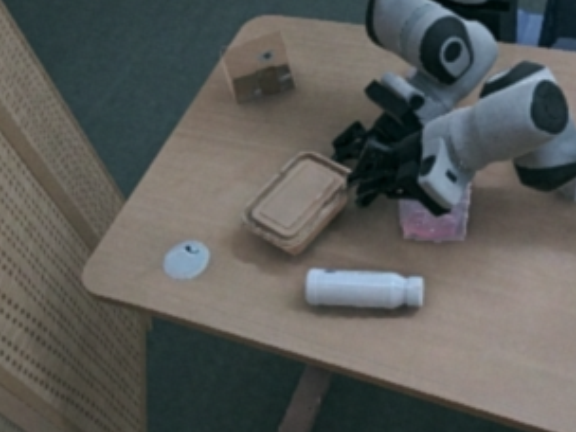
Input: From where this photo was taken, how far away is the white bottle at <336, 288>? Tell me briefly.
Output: Around 1052 mm.
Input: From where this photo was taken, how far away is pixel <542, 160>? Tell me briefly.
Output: Around 983 mm.
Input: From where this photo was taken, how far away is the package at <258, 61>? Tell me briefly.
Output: Around 1357 mm.
